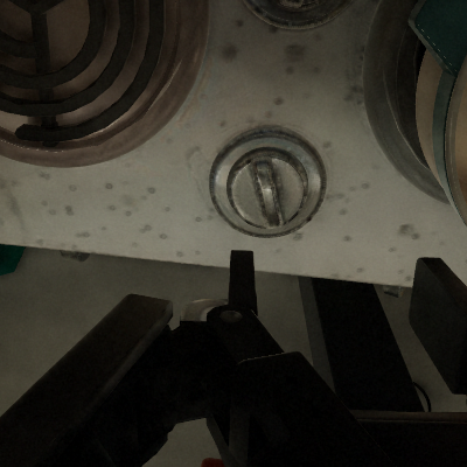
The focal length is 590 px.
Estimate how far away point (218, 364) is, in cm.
12.0
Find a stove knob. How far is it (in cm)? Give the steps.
Pixel: (278, 190)
Opposite edges: (226, 187), (307, 187)
Span in pixels = 307 − 226 = 81 px
Real span ≈ 3.6 cm
Depth = focal length × real span / span in pixels = 590 × 3.6 / 81 = 26.2 cm
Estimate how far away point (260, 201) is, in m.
0.258
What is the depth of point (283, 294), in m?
0.953
